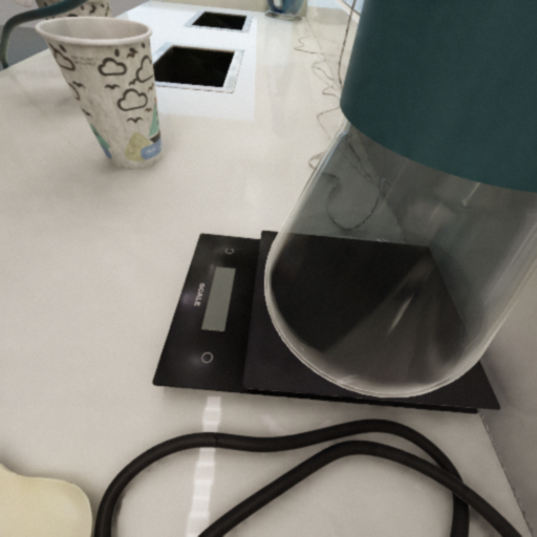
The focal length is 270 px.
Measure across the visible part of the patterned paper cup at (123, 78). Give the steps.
Actual size ≈ 7.9 cm
Edge pixels: (77, 104), (153, 62)
Apparent size = sqrt((153 - 77)^2 + (104 - 62)^2) = 87 px
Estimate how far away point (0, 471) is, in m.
0.12
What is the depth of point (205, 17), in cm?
94.5
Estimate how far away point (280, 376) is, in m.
0.14
